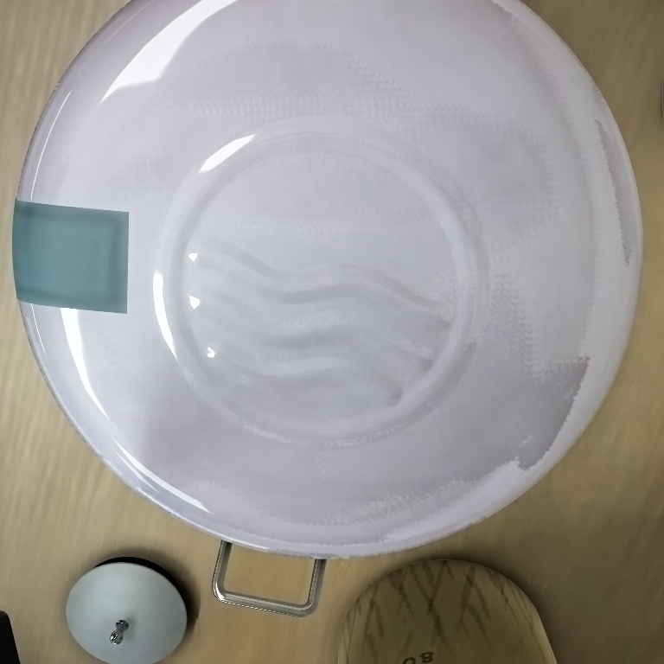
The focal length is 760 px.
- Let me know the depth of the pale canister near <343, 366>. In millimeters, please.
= 113
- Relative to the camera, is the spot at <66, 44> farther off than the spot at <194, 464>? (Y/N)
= Y.
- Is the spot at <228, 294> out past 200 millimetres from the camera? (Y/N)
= N.
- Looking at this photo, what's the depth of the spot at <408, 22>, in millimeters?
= 101
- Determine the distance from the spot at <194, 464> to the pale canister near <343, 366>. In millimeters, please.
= 28
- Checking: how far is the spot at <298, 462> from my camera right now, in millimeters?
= 117
